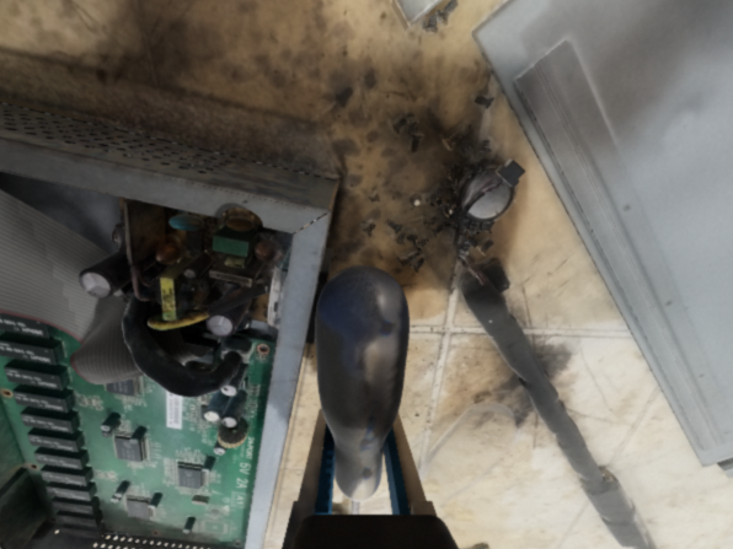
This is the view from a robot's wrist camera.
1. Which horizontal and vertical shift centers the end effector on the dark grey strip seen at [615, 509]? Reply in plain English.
The planar move that aligns the end effector with the dark grey strip is 16.7 centimetres right and 9.4 centimetres down.
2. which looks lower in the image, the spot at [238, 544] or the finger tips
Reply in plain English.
In the image, the spot at [238, 544] appears lower than the finger tips.
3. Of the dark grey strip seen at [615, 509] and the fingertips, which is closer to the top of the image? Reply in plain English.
The fingertips are closer to the top edge than the dark grey strip seen at [615, 509].
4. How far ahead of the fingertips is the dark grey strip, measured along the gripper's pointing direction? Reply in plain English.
Only counting the approach direction, the dark grey strip is forward of the fingertip plane by 4.7 centimetres.
